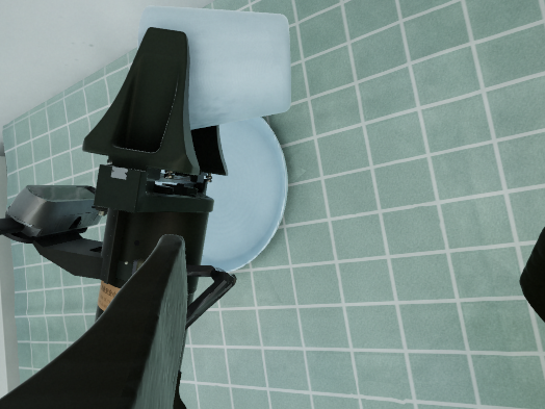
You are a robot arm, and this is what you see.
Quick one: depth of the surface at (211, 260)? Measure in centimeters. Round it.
44 cm.
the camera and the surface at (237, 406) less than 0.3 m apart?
Nope.
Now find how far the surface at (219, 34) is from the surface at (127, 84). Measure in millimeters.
56 mm.
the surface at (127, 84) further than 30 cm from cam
Nope.
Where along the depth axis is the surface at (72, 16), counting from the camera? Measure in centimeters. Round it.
43 cm.
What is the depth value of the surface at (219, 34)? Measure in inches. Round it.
9 in.
